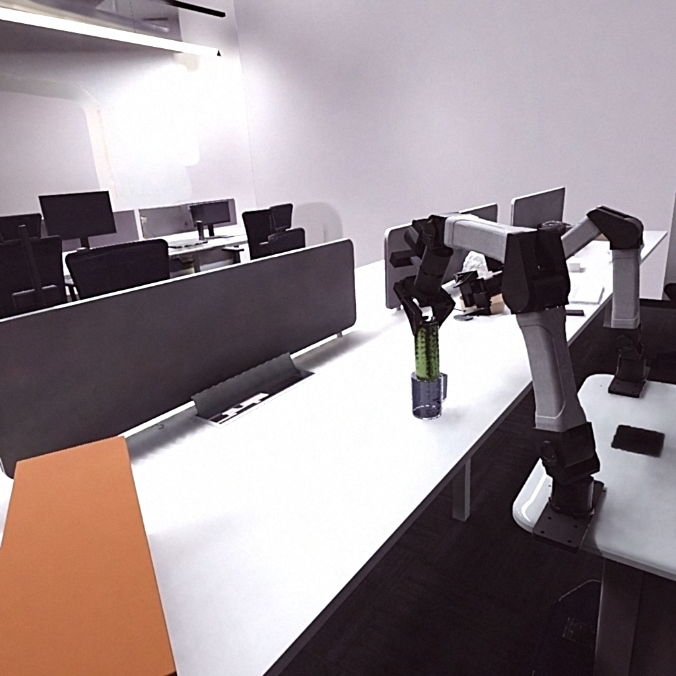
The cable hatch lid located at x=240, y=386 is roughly 0.2 feet across.
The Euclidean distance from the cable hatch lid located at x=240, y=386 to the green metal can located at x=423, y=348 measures 1.8 feet.
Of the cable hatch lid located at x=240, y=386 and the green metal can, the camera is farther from the cable hatch lid.
